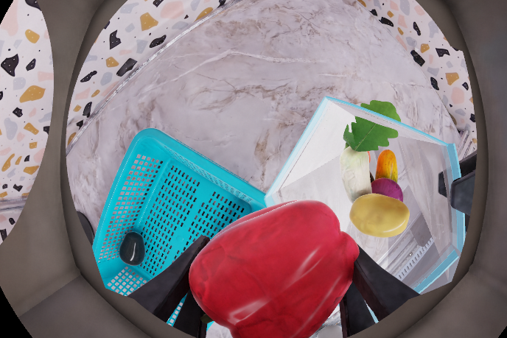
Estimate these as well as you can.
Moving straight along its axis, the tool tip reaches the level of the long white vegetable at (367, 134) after 0.139 metres.
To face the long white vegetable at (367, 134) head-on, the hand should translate 0.110 metres right and 0.009 metres up.
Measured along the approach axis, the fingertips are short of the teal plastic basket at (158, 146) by 0.214 metres.
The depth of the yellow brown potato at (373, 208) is 0.245 metres.
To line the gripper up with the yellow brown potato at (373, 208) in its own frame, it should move 0.140 metres right and 0.091 metres down.
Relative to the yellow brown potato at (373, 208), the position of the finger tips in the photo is lower.
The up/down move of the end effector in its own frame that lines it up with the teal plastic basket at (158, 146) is 0.045 metres down.
